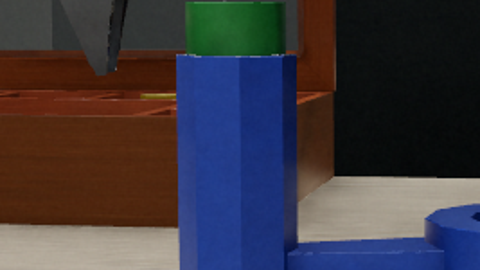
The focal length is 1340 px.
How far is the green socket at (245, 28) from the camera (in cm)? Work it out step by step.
Real size ≈ 3.2 cm
Edges: (185, 28), (285, 28)
Apparent size = 285 - 185 = 100 px
Distance from the camera = focal length · real size / apparent size = 1340 · 3.2 / 100 = 42.9 cm
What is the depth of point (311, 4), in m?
0.785
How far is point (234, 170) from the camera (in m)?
0.420
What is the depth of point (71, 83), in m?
0.811
